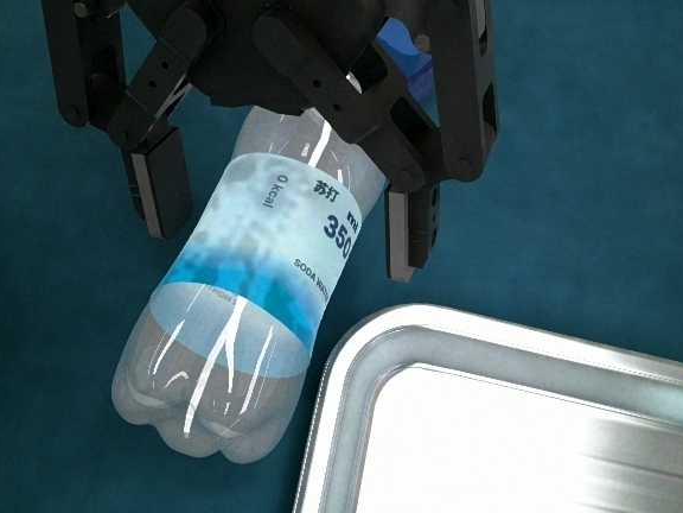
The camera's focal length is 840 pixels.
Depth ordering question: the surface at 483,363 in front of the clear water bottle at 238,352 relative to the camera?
No
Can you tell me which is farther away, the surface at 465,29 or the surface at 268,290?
The surface at 268,290
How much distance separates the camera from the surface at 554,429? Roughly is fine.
32 cm
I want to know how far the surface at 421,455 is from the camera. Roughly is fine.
31 cm
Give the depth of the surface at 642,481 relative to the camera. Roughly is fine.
32 cm
